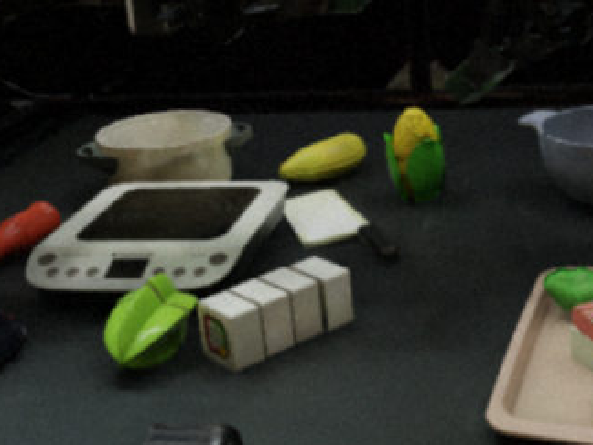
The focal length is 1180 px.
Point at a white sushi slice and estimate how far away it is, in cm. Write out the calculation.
Pixel: (284, 277)
Opposite edges: (280, 269), (319, 334)
Size in the image = sqrt((319 - 280)^2 + (334 - 269)^2) = 76 px
Physical size: about 5.0 cm
Distance = focal length * physical size / size in the image = 1180 * 5.0 / 76 = 77.6 cm
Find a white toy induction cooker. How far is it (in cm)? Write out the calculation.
Pixel: (167, 227)
Opposite edges: (38, 244), (265, 239)
Size in the image = sqrt((265 - 38)^2 + (244 - 239)^2) = 227 px
Physical size: about 16.2 cm
Distance = focal length * physical size / size in the image = 1180 * 16.2 / 227 = 84.2 cm
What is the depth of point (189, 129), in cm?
108.2
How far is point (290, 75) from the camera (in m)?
1.28
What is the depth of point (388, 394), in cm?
68.2
